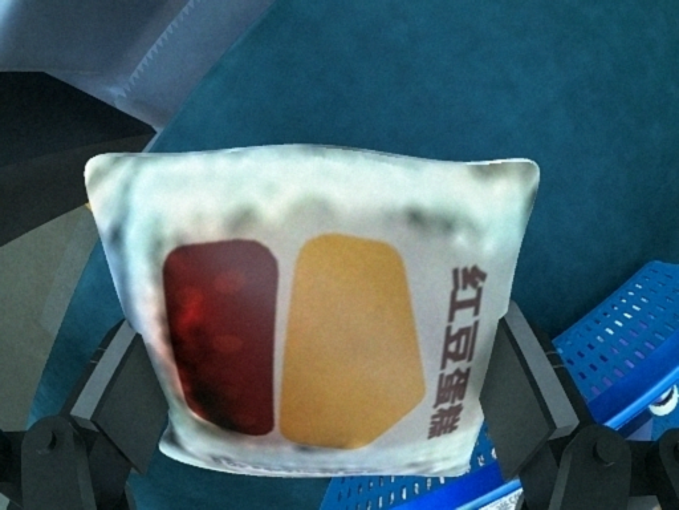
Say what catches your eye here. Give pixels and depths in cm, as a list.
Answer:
- white snack packet [397,288]: 5.9 cm

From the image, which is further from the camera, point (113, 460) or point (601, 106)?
point (601, 106)

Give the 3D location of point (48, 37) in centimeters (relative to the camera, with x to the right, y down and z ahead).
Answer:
(-19.9, -14.8, 14.5)

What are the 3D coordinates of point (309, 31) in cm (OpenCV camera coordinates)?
(-1.3, -9.9, 13.2)

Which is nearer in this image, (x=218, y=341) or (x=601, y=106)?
(x=218, y=341)

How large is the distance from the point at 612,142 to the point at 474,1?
108 millimetres

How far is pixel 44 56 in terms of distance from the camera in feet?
0.509

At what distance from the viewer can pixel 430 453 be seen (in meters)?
0.080

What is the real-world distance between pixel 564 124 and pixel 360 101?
0.106 m

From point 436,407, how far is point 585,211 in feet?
0.524

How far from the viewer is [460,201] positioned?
58 millimetres

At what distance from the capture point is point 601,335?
15.6 centimetres

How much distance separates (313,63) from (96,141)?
326 mm

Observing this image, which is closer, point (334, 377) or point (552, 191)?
point (334, 377)

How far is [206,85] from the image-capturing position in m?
0.140

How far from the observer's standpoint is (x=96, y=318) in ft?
0.625

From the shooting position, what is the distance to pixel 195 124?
14.7cm

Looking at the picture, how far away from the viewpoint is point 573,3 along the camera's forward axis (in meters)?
0.118
